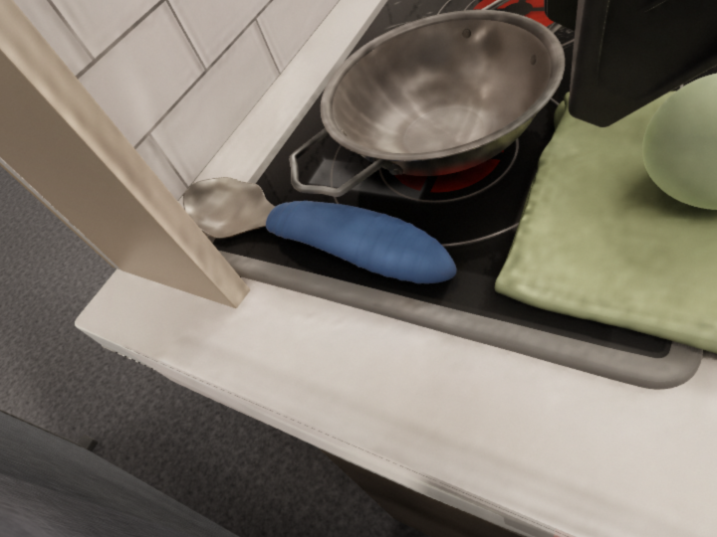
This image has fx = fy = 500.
Comparing how far the silver metal pan at pixel (451,81) and the spot at pixel (356,273) are from the camera, the nearer is the spot at pixel (356,273).
In this image, the depth of the spot at pixel (477,435) is roughly 14.9 centimeters.
The range from the camera to the spot at pixel (505,398) is 15.3 centimeters.
Of the two, the spot at pixel (13,482) and the spot at pixel (248,350), the farther is the spot at pixel (13,482).
